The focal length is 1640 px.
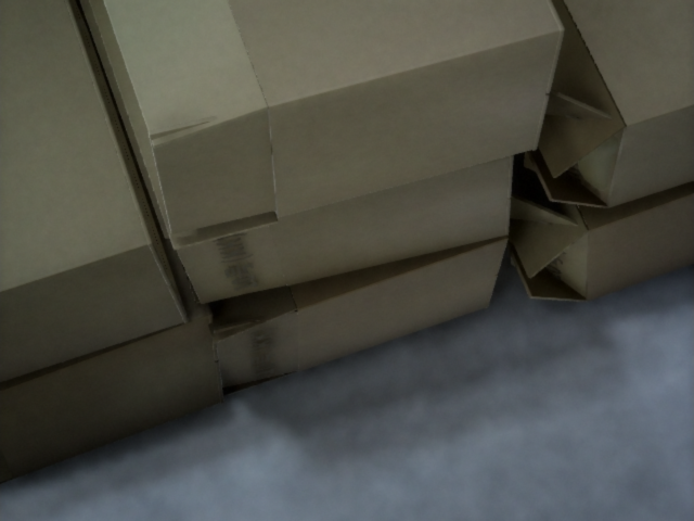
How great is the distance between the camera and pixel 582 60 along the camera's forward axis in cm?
72.9

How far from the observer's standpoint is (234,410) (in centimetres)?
87.7

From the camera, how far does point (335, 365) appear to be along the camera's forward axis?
883 millimetres

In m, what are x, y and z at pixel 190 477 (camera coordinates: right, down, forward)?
(-0.083, 0.114, 0.864)

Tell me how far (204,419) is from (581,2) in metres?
0.305

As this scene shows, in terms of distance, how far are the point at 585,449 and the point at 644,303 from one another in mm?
89

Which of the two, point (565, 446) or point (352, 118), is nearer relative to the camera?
point (352, 118)

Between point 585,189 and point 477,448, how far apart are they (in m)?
0.158

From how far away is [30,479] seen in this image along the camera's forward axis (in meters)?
0.867

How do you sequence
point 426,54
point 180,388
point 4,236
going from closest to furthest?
point 426,54 → point 4,236 → point 180,388

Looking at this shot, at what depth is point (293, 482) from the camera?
86.1cm

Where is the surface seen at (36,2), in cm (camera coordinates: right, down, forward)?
(-14.2, -11.8, 74.9)

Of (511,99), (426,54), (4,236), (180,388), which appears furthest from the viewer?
(180,388)

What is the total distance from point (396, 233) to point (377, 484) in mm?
159

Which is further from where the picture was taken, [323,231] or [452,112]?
[323,231]

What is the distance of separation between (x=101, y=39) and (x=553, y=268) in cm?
27.6

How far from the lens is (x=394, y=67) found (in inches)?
24.35

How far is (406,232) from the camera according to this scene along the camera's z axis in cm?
76.8

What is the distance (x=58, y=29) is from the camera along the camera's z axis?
0.744m

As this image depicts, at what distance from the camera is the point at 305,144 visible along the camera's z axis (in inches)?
25.57

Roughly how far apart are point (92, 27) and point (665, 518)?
38.1 centimetres

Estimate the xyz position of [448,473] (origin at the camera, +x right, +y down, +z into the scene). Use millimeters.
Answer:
(53, 112, 859)

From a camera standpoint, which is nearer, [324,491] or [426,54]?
[426,54]
